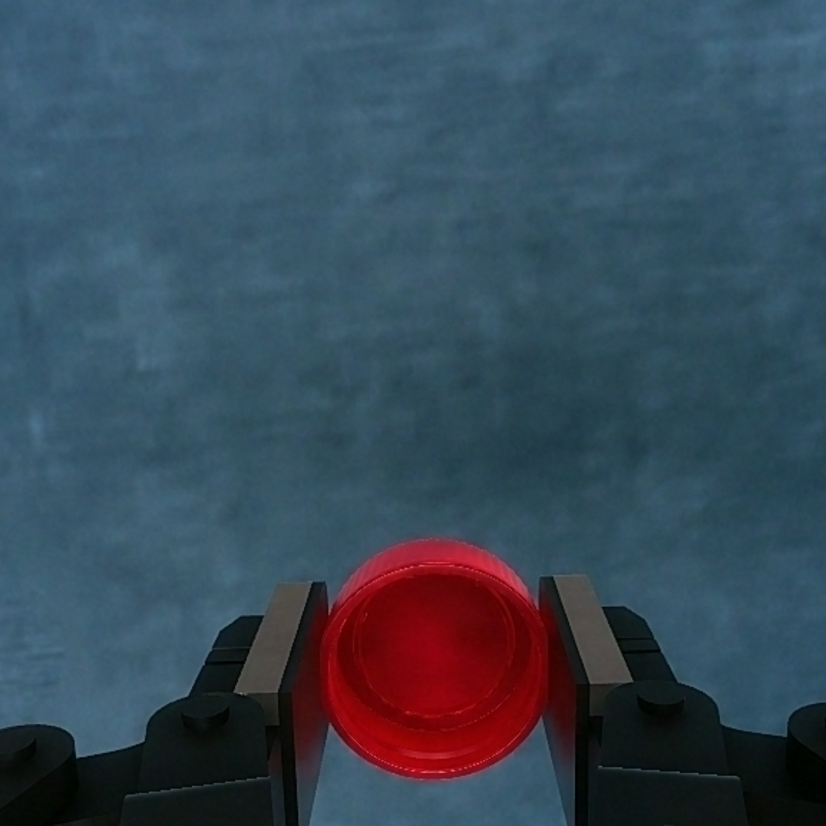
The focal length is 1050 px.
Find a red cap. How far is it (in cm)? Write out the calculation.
Position in the image: (465, 684)
Opposite edges: (433, 539), (433, 779)
Size in the image = 779 − 539 = 240 px
Physical size ≈ 3.4 cm
Depth = focal length × physical size / size in the image = 1050 × 3.4 / 240 = 14.9 cm
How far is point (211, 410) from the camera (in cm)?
23.7
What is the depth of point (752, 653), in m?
0.255
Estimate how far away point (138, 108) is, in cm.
22.3
